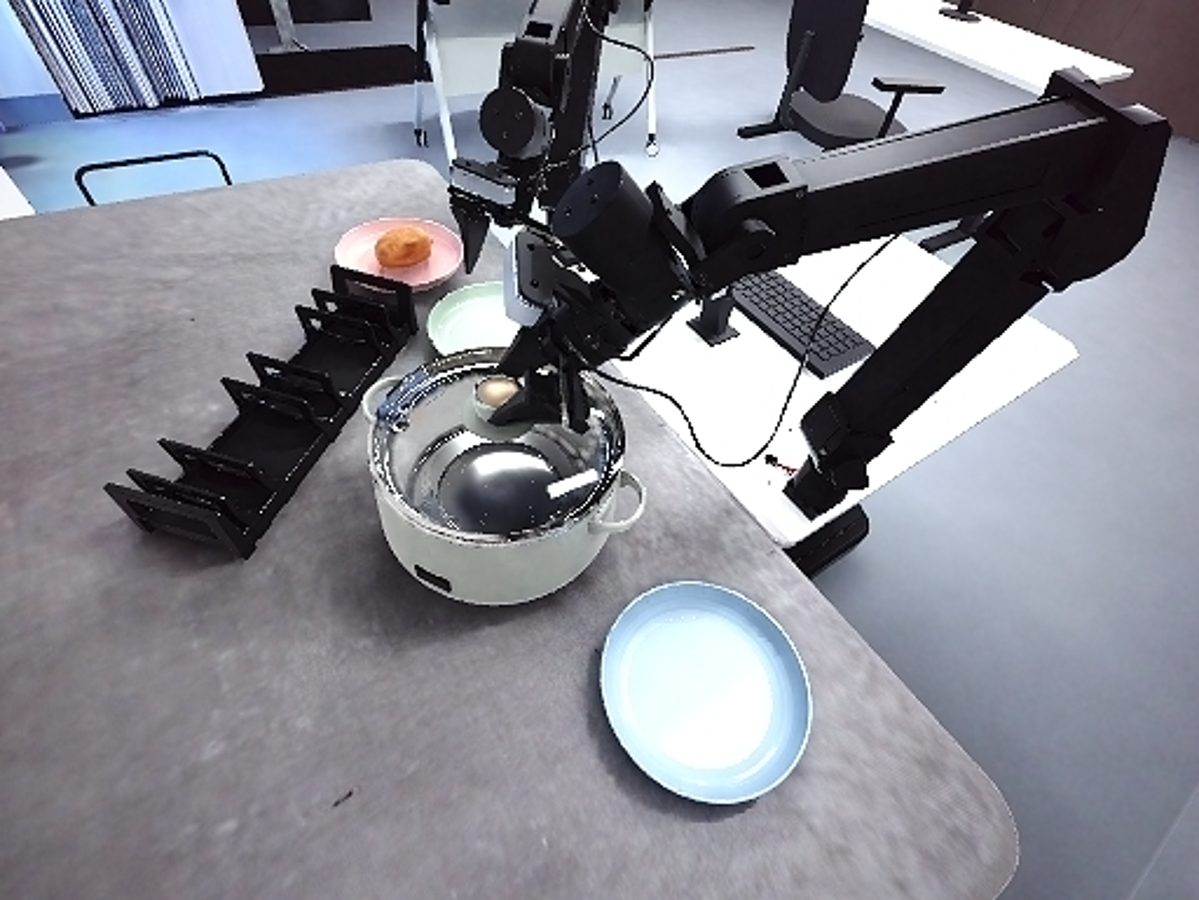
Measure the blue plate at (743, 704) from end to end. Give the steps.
True size ≈ 19.5 cm
Opposite edges: (623, 747), (788, 637)
Size in pixels = √((788 − 623)² + (747 − 637)²) = 198 px
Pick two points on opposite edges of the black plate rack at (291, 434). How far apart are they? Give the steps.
True size ≈ 40.8 cm
Opposite edges: (166, 531), (412, 293)
Size in pixels = √((412 − 166)² + (531 − 293)²) = 342 px
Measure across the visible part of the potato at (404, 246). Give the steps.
True size ≈ 9.1 cm
Opposite edges: (374, 257), (430, 238)
Size in pixels = √((430 − 374)² + (257 − 238)²) = 59 px
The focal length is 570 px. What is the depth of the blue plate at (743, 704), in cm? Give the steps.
Depth = focal length × true size ÷ size in pixels = 570 × 19.5 ÷ 198 = 56.1 cm
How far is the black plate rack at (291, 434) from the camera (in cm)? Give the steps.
Depth = focal length × true size ÷ size in pixels = 570 × 40.8 ÷ 342 = 68.0 cm
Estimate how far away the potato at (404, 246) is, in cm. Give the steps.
Depth = focal length × true size ÷ size in pixels = 570 × 9.1 ÷ 59 = 87.9 cm
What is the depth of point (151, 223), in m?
0.922
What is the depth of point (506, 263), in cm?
40.7
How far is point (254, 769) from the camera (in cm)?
46.8
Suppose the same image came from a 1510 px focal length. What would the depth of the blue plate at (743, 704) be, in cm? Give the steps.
Depth = focal length × true size ÷ size in pixels = 1510 × 19.5 ÷ 198 = 148.7 cm
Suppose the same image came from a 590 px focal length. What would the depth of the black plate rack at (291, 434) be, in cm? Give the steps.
Depth = focal length × true size ÷ size in pixels = 590 × 40.8 ÷ 342 = 70.4 cm
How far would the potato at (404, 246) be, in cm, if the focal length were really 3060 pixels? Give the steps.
Depth = focal length × true size ÷ size in pixels = 3060 × 9.1 ÷ 59 = 472.0 cm
